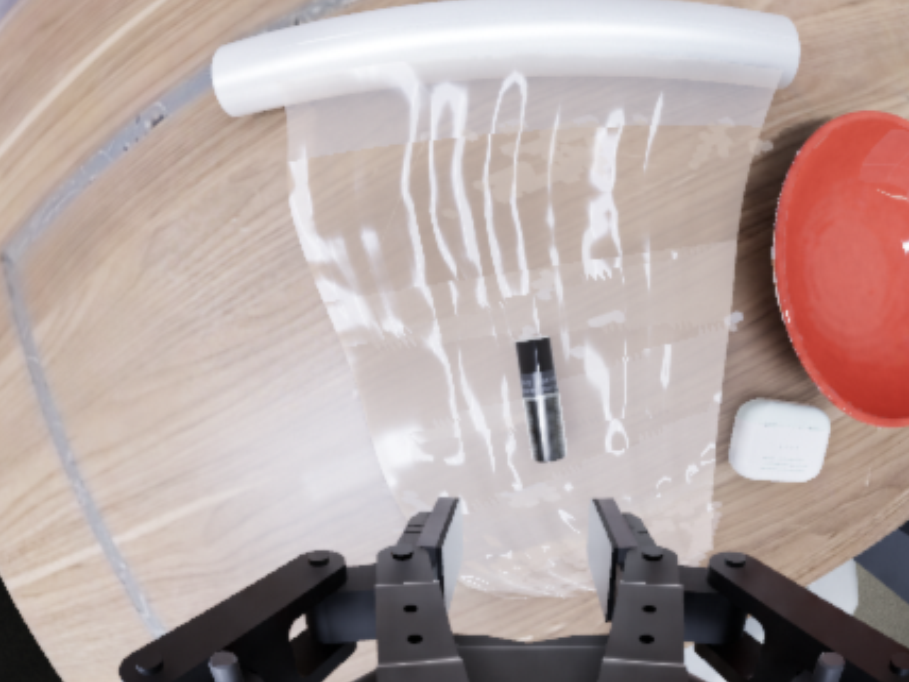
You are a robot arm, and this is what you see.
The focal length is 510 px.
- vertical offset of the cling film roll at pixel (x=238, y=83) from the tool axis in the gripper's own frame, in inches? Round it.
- Up by 7 inches.
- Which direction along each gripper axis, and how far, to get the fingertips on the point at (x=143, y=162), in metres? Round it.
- Left by 0.24 metres, up by 0.17 metres and forward by 0.12 metres.
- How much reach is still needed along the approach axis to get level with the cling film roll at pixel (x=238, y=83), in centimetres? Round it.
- 8 centimetres.
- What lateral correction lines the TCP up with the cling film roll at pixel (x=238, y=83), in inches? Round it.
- Left by 6 inches.
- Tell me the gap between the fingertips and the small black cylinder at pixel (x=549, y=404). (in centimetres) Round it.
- 11 centimetres.
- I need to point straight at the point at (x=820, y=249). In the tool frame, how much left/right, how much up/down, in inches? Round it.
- Right by 7 inches and up by 4 inches.
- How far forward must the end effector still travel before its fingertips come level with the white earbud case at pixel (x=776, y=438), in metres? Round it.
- 0.10 metres.
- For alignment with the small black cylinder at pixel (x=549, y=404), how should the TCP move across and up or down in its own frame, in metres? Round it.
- Right by 0.01 metres and up by 0.02 metres.
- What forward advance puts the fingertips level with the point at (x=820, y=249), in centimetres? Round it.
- 12 centimetres.
